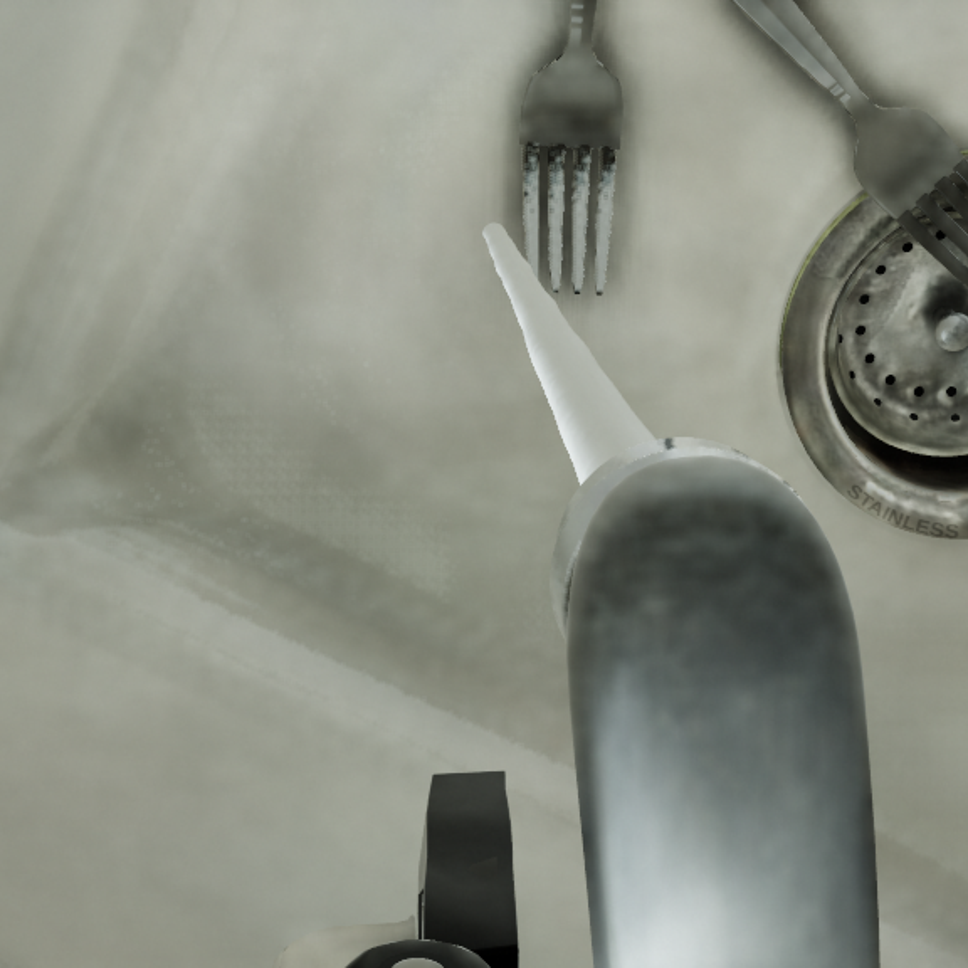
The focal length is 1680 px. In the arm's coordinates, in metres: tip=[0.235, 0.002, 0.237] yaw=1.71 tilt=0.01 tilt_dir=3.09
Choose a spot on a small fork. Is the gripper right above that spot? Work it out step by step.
Small fork: at (580, 101)
Where the gripper would land: (550, 384)
Gap right in the image ≈ 0.006 m
Gap up in the image ≈ 0.079 m
Image right, in the arm's axes = (cos(yaw), sin(yaw)) = (cos(1.71), sin(1.71)) = (-0.139, 0.990)
Image up, in the arm's axes = (-sin(yaw), cos(yaw)) = (-0.990, -0.139)
Move = gap right × image right + gap up × image up = 0.006 × (-0.139, 0.990) + 0.079 × (-0.990, -0.139) = (-0.079, -0.005) m
Target = tip + move = (0.235, 0.002) + (-0.079, -0.005) = (0.156, -0.003) m
Distance to move = √((-0.079)² + (-0.005)²) = 0.079 m
Lined up (within 0.02 m)? 0.079 ≥ 0.02, so no
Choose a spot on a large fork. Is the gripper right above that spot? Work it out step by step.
Large fork: at (899, 148)
Where the gripper would land: (550, 384)
Gap right in the image ≈ 0.097 m
Gap up in the image ≈ 0.066 m
Image right, in the arm's axes = (cos(yaw), sin(yaw)) = (cos(1.71), sin(1.71)) = (-0.139, 0.990)
Image up, in the arm's axes = (-sin(yaw), cos(yaw)) = (-0.990, -0.139)
Move = gap right × image right + gap up × image up = 0.097 × (-0.139, 0.990) + 0.066 × (-0.990, -0.139) = (-0.079, 0.087) m
Target = tip + move = (0.235, 0.002) + (-0.079, 0.087) = (0.156, 0.089) m
Distance to move = √((-0.079)² + 0.087²) = 0.118 m
Lined up (within 0.02 m)? 0.118 ≥ 0.02, so no
